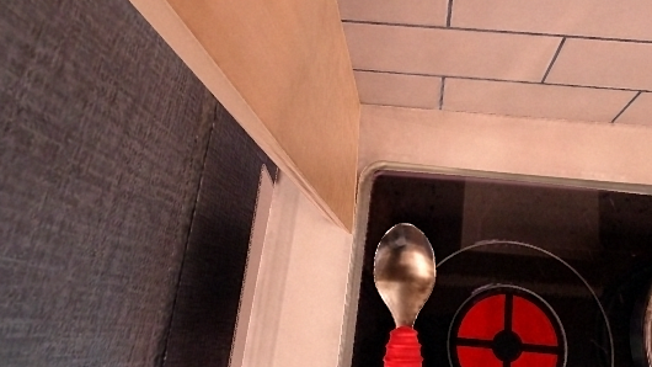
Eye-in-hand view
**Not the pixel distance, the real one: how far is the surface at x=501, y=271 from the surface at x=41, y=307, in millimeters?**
215

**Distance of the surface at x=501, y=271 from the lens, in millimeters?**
217

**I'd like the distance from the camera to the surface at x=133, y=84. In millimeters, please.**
277

